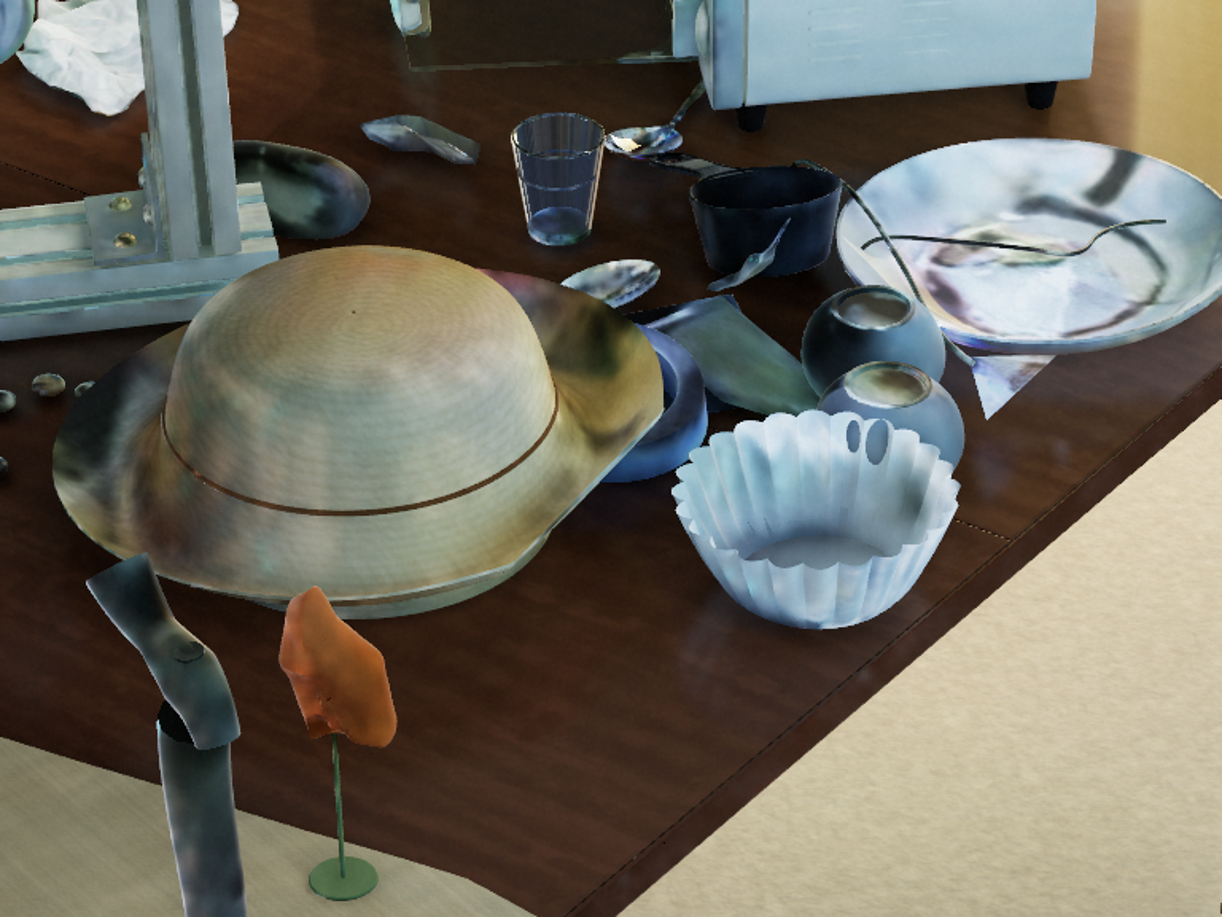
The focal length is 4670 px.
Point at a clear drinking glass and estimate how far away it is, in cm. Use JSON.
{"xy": [551, 180], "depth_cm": 257.0}
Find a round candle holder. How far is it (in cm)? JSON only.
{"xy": [893, 403], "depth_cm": 235.8}
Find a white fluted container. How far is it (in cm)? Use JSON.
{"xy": [802, 529], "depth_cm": 235.4}
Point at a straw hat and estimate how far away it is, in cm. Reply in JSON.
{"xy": [358, 376], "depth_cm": 226.7}
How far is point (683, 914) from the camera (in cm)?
332.8
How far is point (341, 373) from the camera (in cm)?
226.9
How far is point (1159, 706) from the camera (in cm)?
352.9
